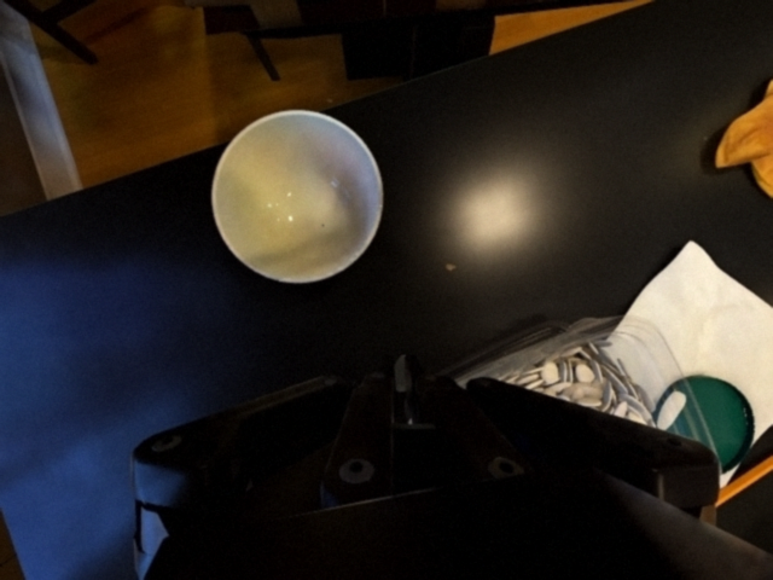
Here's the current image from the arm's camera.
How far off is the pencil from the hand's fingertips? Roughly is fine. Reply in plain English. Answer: My estimate: 34 centimeters.
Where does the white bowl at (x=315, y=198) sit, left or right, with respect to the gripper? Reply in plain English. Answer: Should be left.
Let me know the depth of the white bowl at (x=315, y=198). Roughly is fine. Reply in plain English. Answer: Looks like 23 centimeters.
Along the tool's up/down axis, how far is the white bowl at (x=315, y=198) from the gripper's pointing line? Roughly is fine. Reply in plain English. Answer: Approximately 13 centimeters up.
